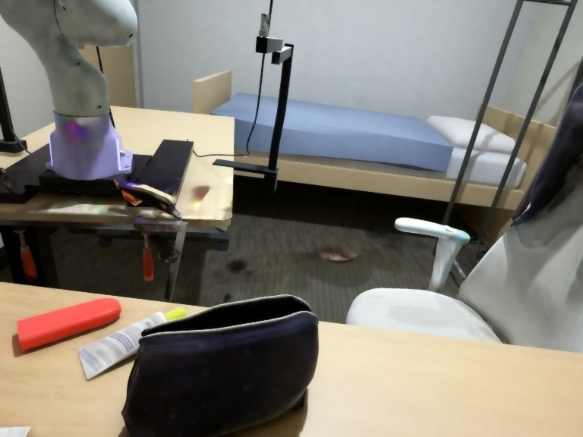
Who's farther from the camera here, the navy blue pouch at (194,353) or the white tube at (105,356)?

white tube

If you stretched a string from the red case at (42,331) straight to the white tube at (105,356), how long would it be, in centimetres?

8.4

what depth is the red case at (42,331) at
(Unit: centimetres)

42.4

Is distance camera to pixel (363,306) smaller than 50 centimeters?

No

